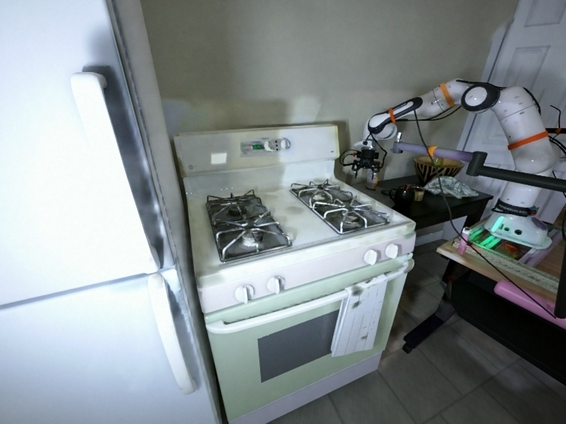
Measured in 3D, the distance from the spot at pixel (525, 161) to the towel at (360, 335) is 89.1 cm.
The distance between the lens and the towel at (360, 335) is 90.1 cm.
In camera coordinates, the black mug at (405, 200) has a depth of 131.2 cm.
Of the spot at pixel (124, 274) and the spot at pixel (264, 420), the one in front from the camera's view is the spot at pixel (124, 274).
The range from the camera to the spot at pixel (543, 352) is 75.9 cm.
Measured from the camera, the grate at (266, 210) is 92.8 cm away.
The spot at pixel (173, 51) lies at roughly 101.6 cm from the camera.
